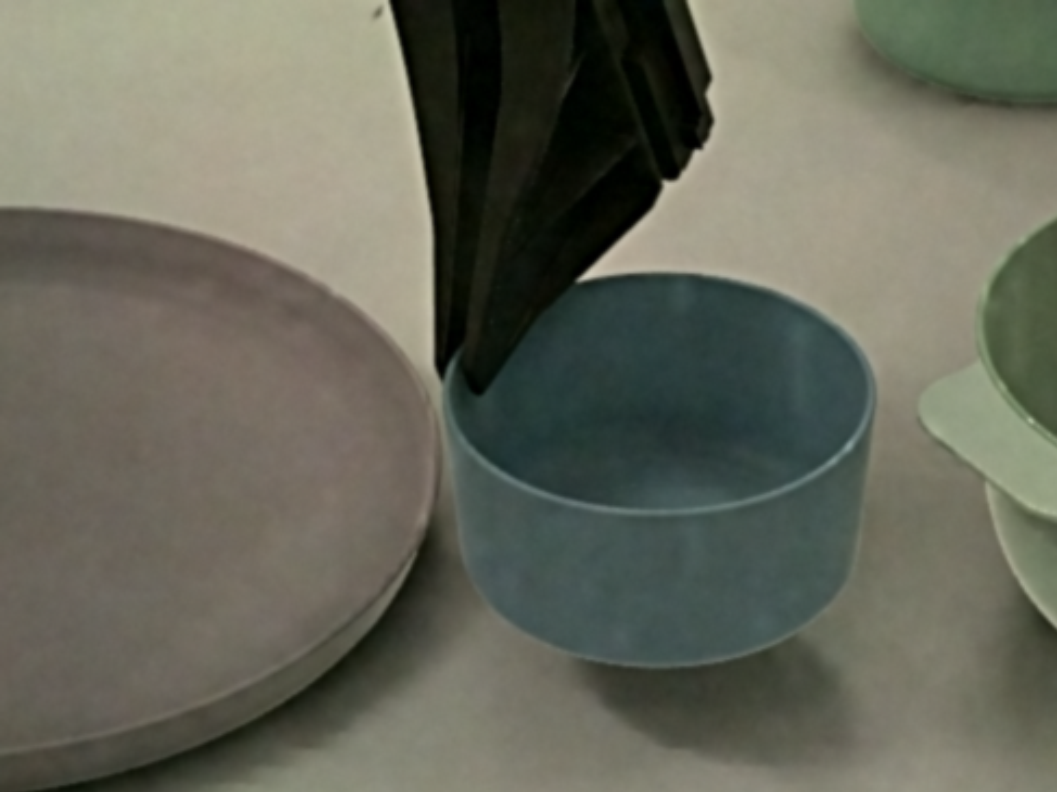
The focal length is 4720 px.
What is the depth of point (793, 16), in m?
1.578
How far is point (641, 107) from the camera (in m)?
1.250
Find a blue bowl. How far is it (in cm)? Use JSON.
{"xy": [717, 513], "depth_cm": 118.3}
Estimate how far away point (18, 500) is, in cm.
132.7
